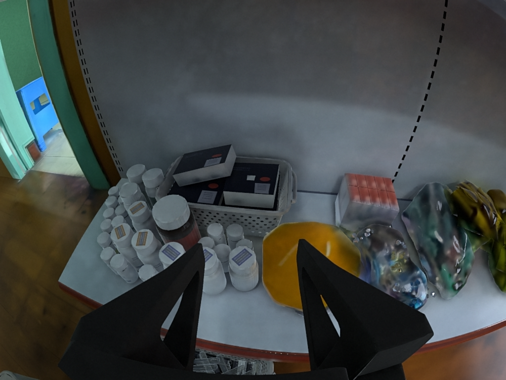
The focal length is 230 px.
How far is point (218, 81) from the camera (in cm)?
36.1
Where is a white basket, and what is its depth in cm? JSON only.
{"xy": [284, 167], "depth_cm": 45.2}
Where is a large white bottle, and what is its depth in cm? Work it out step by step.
Location: (241, 284)
Edge pixels: (230, 278), (258, 274)
Apparent size = √((258 − 230)² + (278 − 274)²) = 28 px
Real size ≈ 4.3 cm
Depth = focal length × real size / apparent size = 230 × 4.3 / 28 = 35.3 cm
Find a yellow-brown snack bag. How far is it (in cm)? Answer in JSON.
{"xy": [475, 225], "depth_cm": 29.7}
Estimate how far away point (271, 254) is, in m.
0.333
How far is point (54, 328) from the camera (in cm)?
37.6
